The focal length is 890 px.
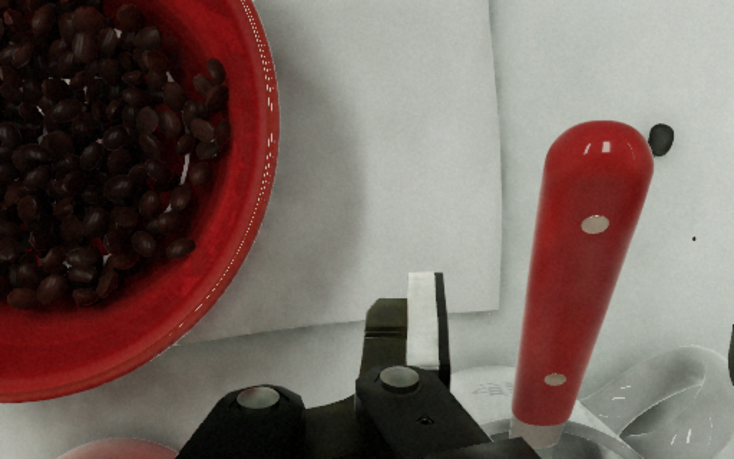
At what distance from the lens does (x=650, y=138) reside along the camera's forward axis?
31.0 cm

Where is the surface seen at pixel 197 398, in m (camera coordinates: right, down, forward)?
(-0.061, 0.060, 0.318)

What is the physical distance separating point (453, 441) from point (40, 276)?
0.753ft

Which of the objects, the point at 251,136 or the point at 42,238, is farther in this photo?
the point at 42,238

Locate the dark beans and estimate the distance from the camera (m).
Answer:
[56, 106], 0.293 m

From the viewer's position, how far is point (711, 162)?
0.311 meters

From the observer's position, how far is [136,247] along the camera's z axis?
298 millimetres

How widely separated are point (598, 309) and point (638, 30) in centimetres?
17.7

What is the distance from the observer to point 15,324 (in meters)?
0.295

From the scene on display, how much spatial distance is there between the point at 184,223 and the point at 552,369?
0.162 meters

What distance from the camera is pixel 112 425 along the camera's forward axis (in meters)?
0.319

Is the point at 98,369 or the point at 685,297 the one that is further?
the point at 685,297

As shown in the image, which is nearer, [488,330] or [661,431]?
[661,431]

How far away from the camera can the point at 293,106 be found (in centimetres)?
31.3

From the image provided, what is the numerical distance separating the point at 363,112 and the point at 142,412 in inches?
5.25

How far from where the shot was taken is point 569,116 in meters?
0.314

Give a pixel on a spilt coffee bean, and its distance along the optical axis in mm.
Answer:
(664, 144), 309 mm

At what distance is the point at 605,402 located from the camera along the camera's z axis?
291 millimetres

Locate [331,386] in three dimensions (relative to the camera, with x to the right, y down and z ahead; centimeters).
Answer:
(-1.3, 5.6, 31.6)
